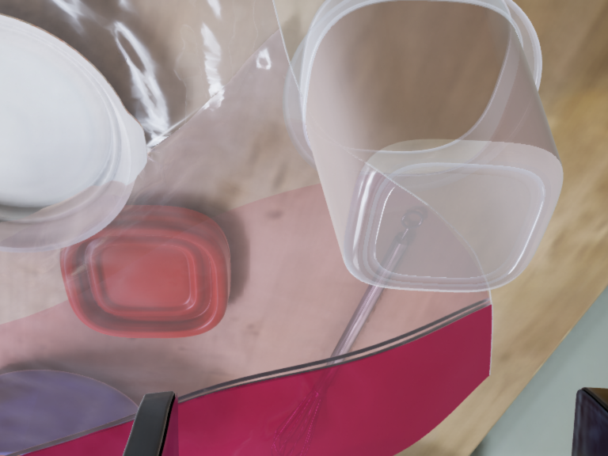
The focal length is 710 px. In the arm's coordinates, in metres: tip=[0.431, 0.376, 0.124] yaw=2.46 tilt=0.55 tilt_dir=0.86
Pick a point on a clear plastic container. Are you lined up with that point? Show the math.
Clear plastic container: at (461, 104)
Where the gripper would land: (336, 222)
Offset right in the image ≈ 0.024 m
Offset up in the image ≈ 0.053 m
Image right, in the arm's axes = (cos(yaw), sin(yaw)) = (cos(2.46), sin(2.46)) = (-0.777, 0.630)
Image up, in the arm's axes = (-sin(yaw), cos(yaw)) = (-0.630, -0.777)
Move = offset right × image right + offset up × image up = 0.024 × (-0.777, 0.630) + 0.053 × (-0.630, -0.777) = (-0.052, -0.026) m
Goal = tip + move = (0.431, 0.376) + (-0.052, -0.026) = (0.379, 0.350) m
Distance to move = √((-0.052)² + (-0.026)²) = 0.058 m
Lined up (within 0.02 m)? 0.058 ≥ 0.02, so no
